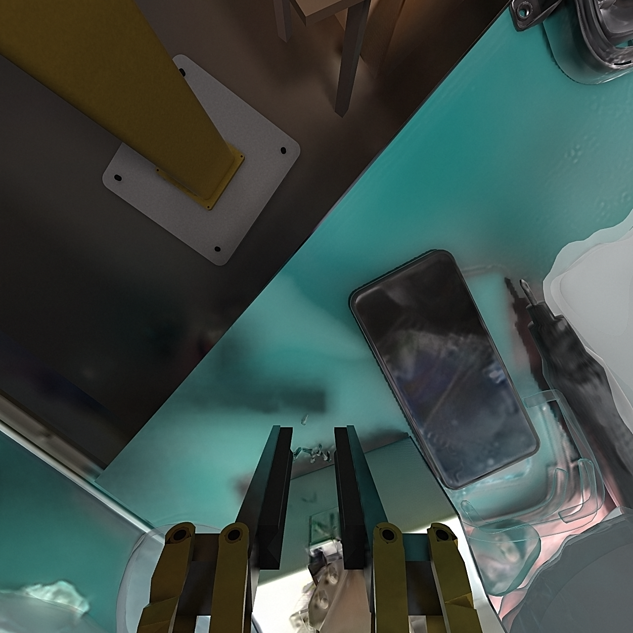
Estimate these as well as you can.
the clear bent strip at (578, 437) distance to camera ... 20.8 cm
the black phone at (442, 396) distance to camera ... 21.2 cm
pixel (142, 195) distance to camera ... 87.6 cm
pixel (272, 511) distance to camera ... 11.4 cm
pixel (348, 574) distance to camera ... 15.1 cm
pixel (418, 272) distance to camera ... 20.2 cm
